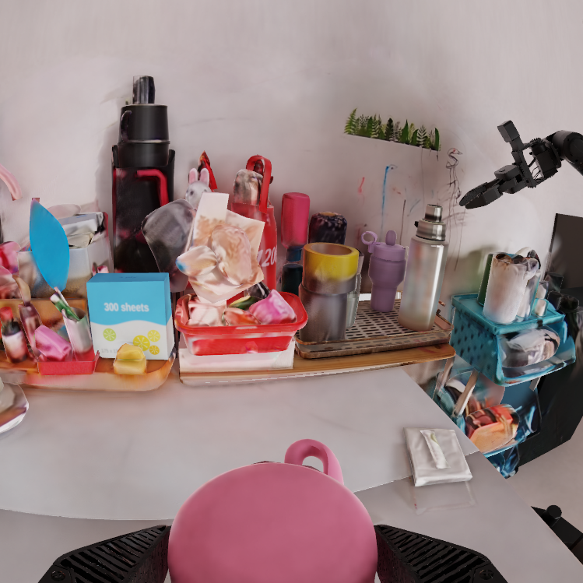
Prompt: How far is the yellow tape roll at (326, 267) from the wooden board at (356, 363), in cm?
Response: I'd say 19.7 cm.

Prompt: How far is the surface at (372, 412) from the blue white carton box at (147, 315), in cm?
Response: I'd say 39.2 cm.

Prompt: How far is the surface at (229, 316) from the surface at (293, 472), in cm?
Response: I'd say 44.2 cm.

